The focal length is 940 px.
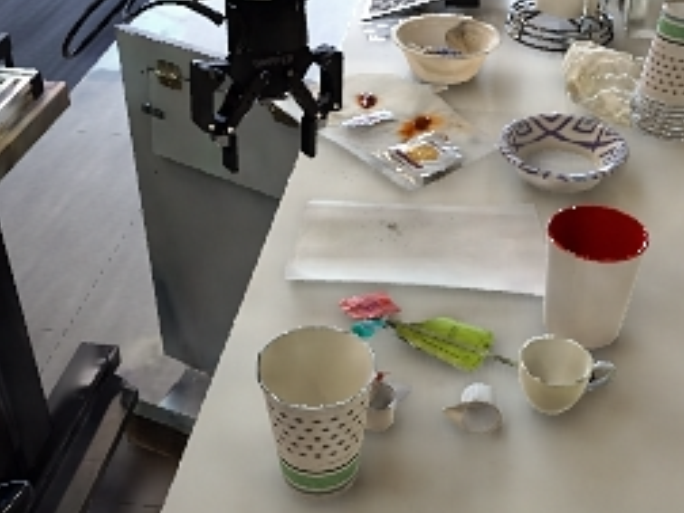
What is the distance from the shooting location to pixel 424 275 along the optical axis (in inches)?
37.09

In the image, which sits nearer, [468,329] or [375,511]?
[375,511]

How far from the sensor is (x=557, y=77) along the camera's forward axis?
4.369ft

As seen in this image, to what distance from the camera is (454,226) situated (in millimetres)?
1022

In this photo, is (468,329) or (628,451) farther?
(468,329)

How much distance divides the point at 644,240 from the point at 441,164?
346 mm

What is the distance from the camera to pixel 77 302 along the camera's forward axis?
2313 mm

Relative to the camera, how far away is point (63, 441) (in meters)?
1.734

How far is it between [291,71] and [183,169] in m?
0.846

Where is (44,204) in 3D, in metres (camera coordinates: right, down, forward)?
(-0.823, -0.143, 2.667)

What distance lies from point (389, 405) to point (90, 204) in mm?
2054

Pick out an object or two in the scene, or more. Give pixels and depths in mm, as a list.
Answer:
- white paper sheet [424, 242]: 1000 mm
- white bowl [438, 25]: 1372 mm
- paper cup [310, 397]: 748 mm

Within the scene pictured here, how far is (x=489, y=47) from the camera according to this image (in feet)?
4.197

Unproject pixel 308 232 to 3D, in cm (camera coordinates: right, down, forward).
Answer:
(-3.6, -2.6, 101.7)

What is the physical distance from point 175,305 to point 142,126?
0.392 meters

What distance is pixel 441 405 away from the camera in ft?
2.644

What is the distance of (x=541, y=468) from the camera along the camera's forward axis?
0.747 m
